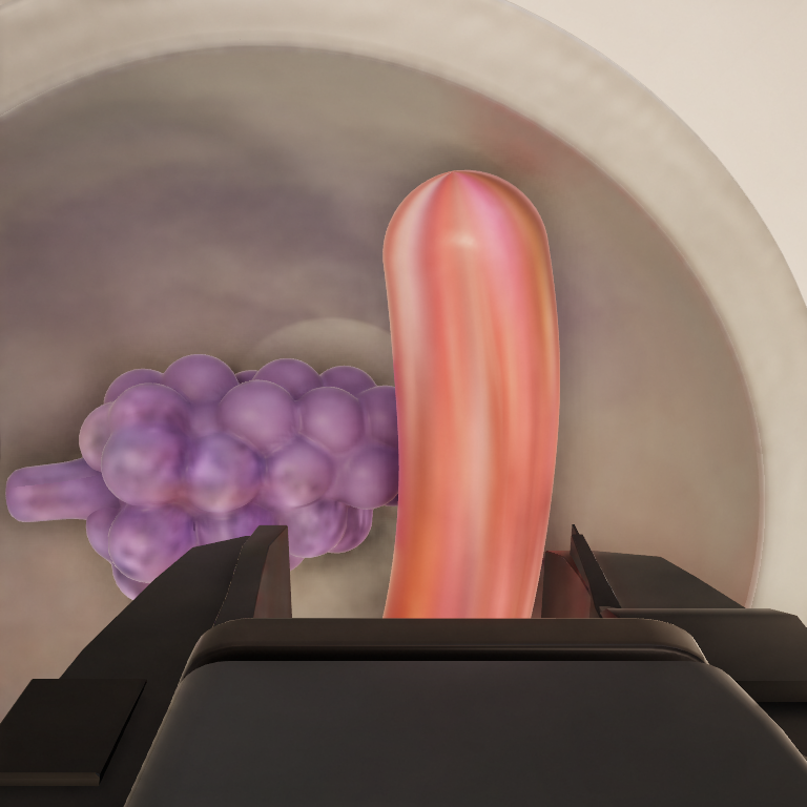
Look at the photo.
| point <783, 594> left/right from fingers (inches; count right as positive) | 2.1 |
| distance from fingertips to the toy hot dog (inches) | 1.1 |
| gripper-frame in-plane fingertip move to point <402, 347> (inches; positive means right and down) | [-0.1, -1.2] |
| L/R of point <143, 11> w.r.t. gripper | left |
